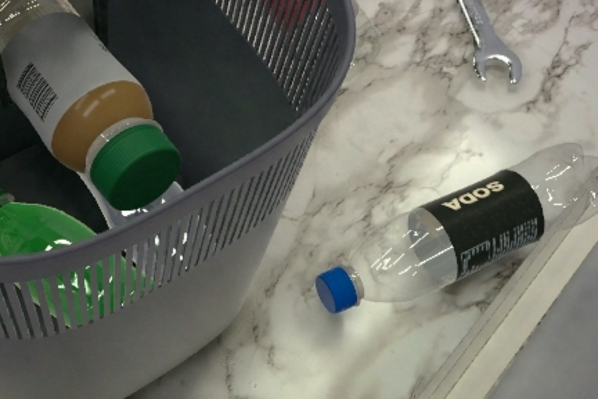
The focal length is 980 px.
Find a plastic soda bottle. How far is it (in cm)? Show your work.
Location: (407, 248)
Endpoints: (456, 191), (489, 264)
Apparent span = √((489 − 456)² + (264 − 191)²) = 80 px
Actual span ≈ 5.7 cm
Depth = focal length × actual span ÷ apparent span = 980 × 5.7 ÷ 80 = 69.8 cm
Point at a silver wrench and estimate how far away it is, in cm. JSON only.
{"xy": [483, 31], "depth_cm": 84.0}
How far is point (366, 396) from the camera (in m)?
0.683
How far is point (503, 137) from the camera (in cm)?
79.9
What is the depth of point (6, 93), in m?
0.479
